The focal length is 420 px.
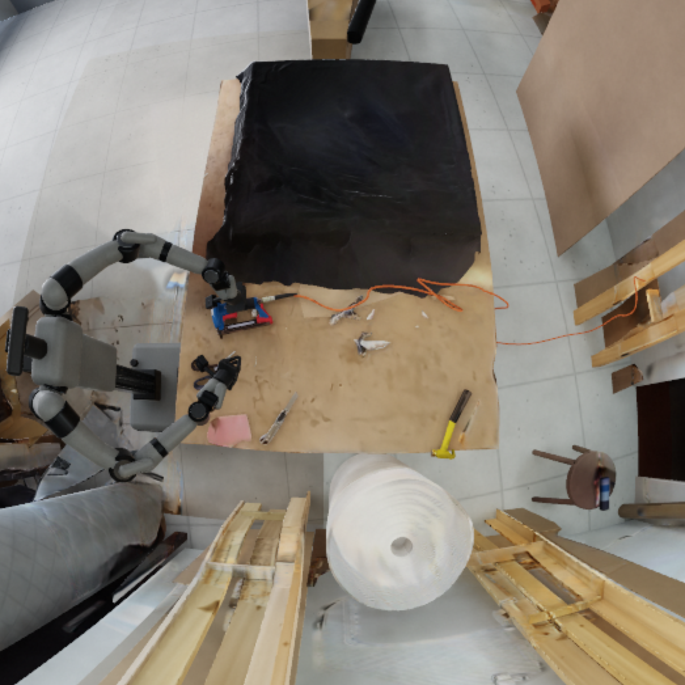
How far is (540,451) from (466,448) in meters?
1.042

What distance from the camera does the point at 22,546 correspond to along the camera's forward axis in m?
0.993

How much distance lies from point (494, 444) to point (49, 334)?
4.849ft

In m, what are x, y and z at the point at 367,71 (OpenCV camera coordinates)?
(0.125, -1.204, 1.614)

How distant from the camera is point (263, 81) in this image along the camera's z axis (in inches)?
62.81

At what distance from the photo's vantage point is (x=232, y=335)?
147.5cm

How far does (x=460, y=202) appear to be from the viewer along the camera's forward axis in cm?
149.3

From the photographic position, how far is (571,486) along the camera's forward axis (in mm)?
1784

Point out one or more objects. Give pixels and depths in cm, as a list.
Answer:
- black sheet (312, 206): 148.9 cm

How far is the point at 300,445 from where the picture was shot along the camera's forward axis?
141.2 cm

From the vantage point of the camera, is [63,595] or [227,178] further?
[227,178]

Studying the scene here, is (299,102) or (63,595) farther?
(299,102)

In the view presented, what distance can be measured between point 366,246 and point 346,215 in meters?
0.135

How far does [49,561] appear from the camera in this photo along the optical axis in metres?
1.070

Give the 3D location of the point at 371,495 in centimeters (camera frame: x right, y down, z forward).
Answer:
(8.9, 46.1, 121.4)

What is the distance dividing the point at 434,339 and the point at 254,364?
641 mm

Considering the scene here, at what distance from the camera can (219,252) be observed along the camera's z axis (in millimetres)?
1509

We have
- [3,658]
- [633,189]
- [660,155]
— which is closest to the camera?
[3,658]
